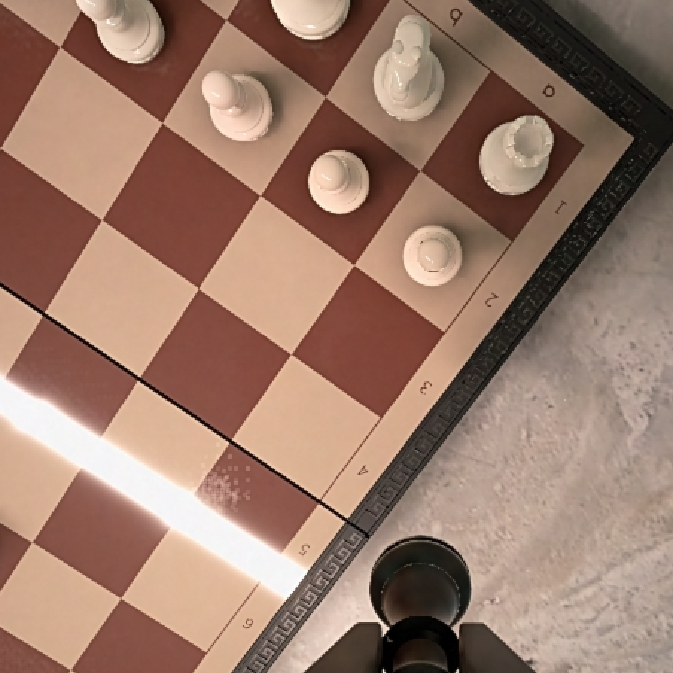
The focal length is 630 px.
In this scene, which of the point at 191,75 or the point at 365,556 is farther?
the point at 365,556

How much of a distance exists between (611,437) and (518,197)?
82mm

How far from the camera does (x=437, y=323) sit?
176 mm

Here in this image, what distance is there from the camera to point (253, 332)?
0.600 feet

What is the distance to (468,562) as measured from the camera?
0.654 ft

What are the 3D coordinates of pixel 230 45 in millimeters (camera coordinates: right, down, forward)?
(-26, -75, 176)

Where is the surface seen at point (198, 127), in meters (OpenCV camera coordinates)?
(-0.035, -0.055, 0.179)

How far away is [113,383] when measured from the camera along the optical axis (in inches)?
7.46

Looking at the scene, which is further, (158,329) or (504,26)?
(158,329)

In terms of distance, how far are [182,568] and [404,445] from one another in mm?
78

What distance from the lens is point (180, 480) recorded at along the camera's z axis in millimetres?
190

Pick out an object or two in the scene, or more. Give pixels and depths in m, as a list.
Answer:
- white chess pawn (127,36): 0.170 m
- white chess rook (514,161): 0.144 m

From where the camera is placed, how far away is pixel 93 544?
19.6 centimetres

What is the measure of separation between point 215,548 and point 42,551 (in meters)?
0.053

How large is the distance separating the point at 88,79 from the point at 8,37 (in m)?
0.022

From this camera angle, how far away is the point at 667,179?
0.180 metres

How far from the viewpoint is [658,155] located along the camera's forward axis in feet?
0.536
